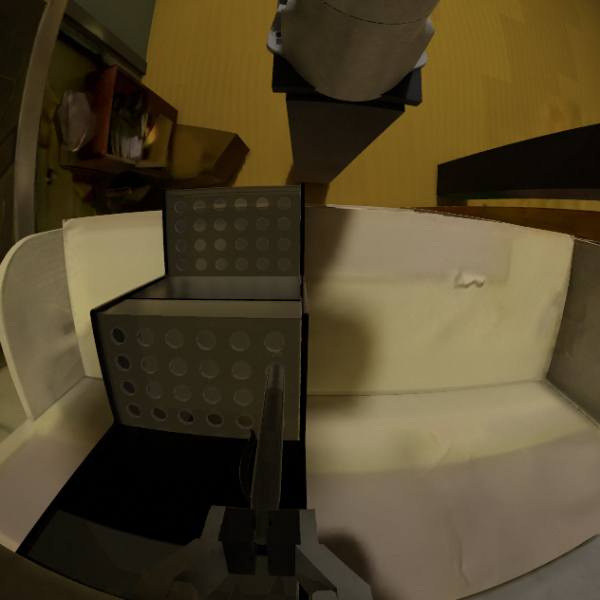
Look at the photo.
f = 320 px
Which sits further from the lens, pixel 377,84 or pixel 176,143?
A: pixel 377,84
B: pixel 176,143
B
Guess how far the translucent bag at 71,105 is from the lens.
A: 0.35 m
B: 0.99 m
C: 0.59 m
C
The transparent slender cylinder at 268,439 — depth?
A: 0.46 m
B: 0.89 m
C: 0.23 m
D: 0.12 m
D
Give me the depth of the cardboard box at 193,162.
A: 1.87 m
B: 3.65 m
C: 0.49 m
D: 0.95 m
D
